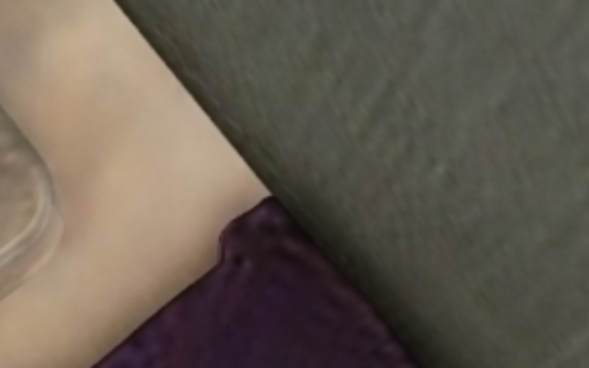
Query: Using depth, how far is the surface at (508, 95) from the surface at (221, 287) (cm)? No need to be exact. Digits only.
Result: 10
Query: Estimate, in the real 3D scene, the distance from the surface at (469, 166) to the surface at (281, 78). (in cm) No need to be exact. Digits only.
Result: 6
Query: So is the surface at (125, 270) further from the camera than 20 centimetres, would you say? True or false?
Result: True.
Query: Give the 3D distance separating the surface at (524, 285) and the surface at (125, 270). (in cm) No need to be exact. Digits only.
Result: 9
